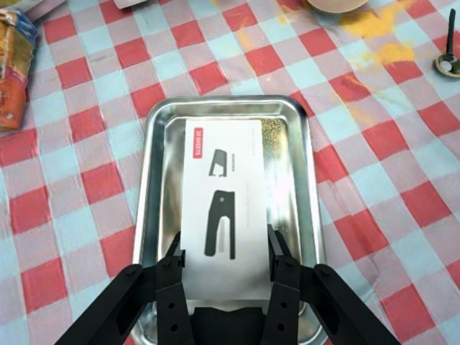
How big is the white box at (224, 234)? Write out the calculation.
True size ≈ 12.4 cm
Edge pixels: (219, 118), (227, 299)
Size in pixels = √((227 − 219)² + (299 − 118)²) = 181 px
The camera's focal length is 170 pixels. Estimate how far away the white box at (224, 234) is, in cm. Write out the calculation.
Distance = focal length × true size ÷ size in pixels = 170 × 12.4 ÷ 181 = 11.6 cm
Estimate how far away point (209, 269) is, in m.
0.112
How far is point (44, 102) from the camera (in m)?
0.219
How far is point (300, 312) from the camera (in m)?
0.166
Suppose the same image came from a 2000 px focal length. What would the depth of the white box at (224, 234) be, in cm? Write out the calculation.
Distance = focal length × true size ÷ size in pixels = 2000 × 12.4 ÷ 181 = 137.0 cm
